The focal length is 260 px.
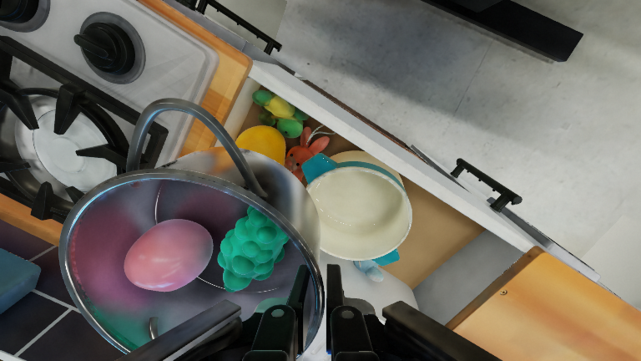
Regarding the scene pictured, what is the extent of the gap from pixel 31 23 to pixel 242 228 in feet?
0.760

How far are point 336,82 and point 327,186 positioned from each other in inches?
19.83

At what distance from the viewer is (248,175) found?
0.359ft

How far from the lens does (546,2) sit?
2.174 feet

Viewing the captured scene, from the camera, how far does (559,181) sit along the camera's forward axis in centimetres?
81.8

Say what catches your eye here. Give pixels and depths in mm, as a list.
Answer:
- stove knob (97, 40): 189 mm
- pink rounded toy (171, 259): 144 mm

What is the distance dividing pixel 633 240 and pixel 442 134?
75.1cm

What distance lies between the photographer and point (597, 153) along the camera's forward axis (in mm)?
782

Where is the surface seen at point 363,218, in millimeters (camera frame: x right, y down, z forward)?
(58, 51, 357)

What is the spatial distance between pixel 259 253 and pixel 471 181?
0.854 meters

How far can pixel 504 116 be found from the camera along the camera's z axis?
29.97 inches

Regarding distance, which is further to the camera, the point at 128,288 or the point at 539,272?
the point at 539,272

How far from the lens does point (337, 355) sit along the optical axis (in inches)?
2.84

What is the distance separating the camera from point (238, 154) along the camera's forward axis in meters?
0.105

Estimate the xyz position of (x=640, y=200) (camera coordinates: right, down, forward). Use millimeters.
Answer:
(996, 64, 825)

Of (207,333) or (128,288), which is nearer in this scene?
(207,333)

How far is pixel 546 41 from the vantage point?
25.92 inches

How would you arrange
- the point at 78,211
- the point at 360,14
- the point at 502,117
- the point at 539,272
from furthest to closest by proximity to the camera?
1. the point at 502,117
2. the point at 360,14
3. the point at 539,272
4. the point at 78,211
